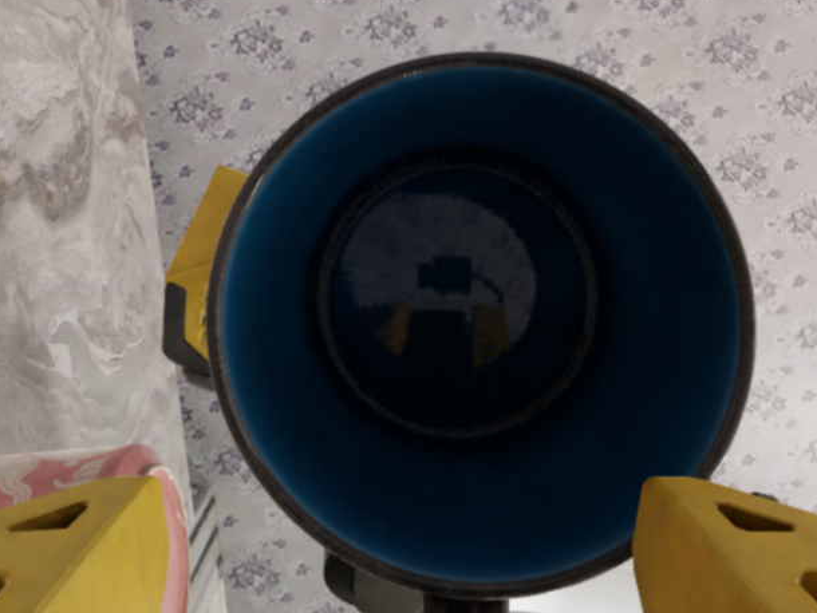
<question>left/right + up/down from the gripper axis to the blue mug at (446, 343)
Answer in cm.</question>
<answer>right: 1.3 cm, then down: 5.1 cm</answer>
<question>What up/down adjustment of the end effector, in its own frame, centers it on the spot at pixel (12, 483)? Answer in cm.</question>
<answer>down: 12.3 cm</answer>
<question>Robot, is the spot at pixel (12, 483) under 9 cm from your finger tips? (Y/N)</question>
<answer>N</answer>
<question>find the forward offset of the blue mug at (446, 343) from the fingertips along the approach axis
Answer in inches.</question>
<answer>4.2 in</answer>
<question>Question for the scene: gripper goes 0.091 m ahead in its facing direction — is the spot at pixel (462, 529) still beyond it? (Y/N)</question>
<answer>N</answer>
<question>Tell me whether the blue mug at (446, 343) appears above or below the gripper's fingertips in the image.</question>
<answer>above</answer>
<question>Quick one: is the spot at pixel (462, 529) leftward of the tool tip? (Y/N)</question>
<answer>N</answer>
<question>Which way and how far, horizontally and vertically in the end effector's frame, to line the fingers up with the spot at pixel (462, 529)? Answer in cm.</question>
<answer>right: 1.2 cm, then down: 5.1 cm</answer>
